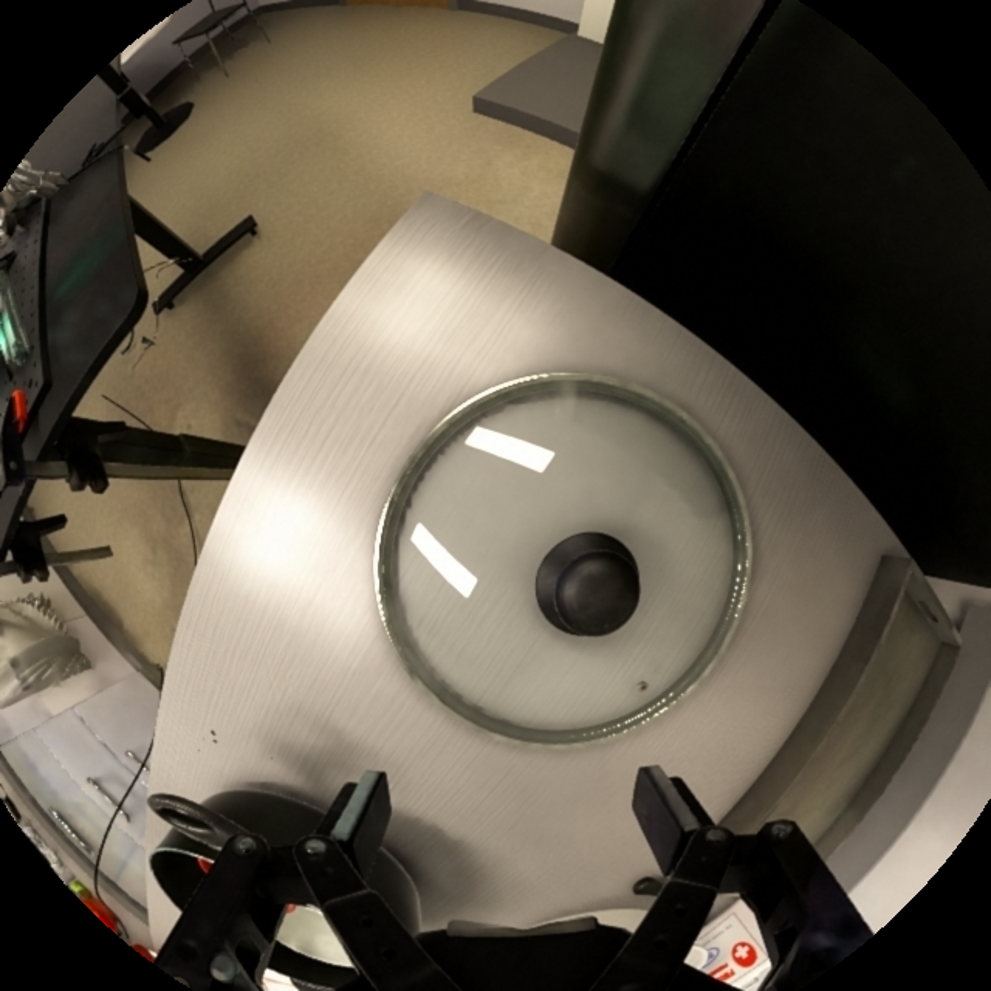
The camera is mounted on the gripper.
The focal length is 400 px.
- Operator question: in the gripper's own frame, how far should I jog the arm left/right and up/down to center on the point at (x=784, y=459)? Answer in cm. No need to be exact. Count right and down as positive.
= (+21, -13)
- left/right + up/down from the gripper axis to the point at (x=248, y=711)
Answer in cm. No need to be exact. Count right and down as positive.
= (-20, +6)
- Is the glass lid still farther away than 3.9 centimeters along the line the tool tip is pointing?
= yep
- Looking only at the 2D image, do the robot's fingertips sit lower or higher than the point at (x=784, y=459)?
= lower
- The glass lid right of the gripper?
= yep
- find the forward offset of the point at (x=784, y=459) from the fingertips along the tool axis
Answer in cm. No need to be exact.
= 12
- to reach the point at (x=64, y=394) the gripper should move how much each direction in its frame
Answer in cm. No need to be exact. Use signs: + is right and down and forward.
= (-37, -19, +6)
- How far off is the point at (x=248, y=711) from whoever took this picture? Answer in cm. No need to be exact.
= 24
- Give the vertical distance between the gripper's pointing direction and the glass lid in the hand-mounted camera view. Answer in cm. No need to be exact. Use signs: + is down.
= -7
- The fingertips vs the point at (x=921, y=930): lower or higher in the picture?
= higher
